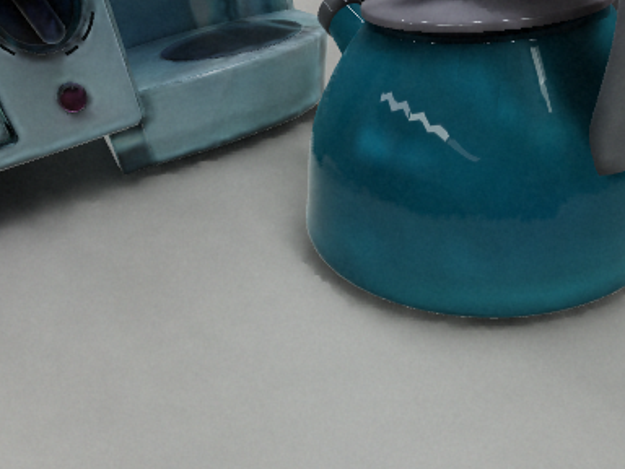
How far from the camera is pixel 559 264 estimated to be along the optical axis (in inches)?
5.51

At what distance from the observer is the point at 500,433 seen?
0.396ft

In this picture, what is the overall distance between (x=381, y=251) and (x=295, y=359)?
0.133 ft

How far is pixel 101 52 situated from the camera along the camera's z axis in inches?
8.75

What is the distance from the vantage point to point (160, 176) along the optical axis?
267 mm

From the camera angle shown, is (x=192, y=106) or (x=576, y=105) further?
(x=192, y=106)

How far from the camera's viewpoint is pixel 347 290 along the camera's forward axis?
0.561 feet

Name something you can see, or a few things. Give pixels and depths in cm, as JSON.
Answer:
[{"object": "teal kettle", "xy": [524, 162], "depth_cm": 13.1}]

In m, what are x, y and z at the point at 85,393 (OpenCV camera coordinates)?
(-0.066, 0.046, 0.149)

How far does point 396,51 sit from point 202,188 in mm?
132

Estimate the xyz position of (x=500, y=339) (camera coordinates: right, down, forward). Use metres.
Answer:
(0.053, 0.029, 0.144)

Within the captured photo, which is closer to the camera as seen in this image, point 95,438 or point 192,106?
point 95,438

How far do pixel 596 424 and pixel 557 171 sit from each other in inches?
2.40

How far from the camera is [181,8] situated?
34.4 cm

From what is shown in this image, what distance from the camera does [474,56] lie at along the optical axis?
0.134 m

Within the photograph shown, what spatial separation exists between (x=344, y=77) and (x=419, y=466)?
4.42 inches

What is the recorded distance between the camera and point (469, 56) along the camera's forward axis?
134 millimetres

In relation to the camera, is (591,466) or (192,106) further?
(192,106)
